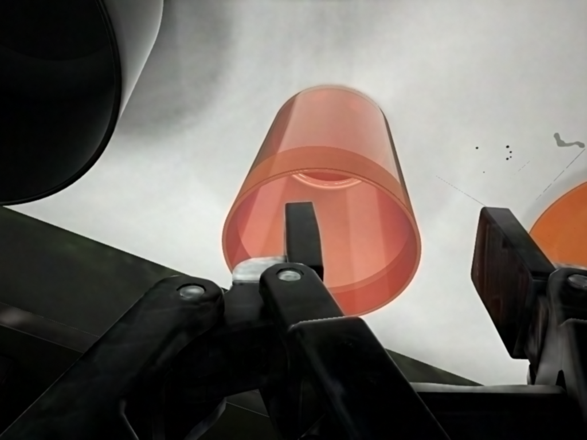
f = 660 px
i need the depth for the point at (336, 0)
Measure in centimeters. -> 27.4 cm.
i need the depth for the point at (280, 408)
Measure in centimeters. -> 12.5 cm.
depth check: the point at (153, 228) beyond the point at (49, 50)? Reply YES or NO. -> YES.
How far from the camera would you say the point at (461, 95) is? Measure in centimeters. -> 29.5 cm.
